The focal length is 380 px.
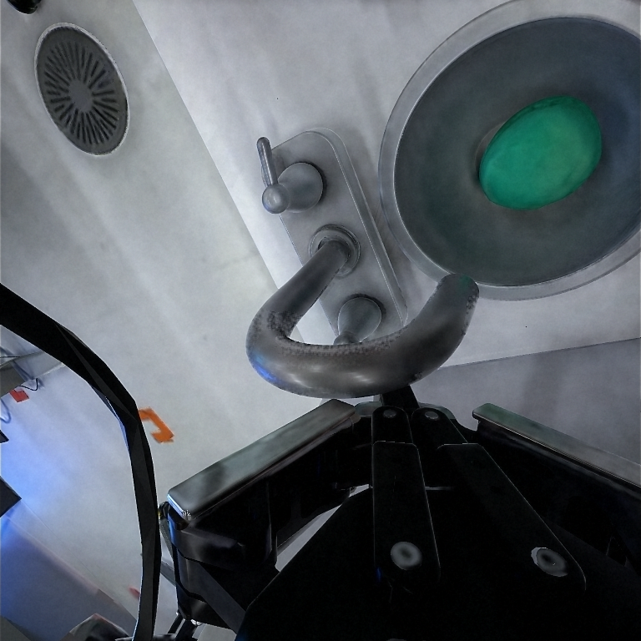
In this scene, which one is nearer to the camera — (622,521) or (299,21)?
(622,521)

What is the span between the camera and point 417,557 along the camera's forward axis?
0.220 ft

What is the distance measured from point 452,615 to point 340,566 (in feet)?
0.067

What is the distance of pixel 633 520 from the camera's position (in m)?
0.083

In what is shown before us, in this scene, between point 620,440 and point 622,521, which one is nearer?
point 622,521

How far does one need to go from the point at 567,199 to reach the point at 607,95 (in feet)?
0.204

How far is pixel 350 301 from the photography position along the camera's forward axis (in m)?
0.271

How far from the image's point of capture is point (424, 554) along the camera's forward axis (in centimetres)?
6.8

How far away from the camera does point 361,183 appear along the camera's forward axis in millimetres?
254

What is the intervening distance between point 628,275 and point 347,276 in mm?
170

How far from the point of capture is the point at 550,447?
0.335 ft

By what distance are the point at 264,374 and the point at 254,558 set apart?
7.3 centimetres

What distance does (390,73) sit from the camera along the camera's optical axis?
0.218 meters

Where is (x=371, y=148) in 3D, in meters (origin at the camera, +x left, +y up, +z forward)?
(-0.033, 0.109, 0.241)

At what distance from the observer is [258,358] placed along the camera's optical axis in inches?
5.74

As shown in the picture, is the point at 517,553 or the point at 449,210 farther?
the point at 449,210

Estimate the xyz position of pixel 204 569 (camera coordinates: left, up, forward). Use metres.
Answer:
(0.024, -0.052, 0.079)

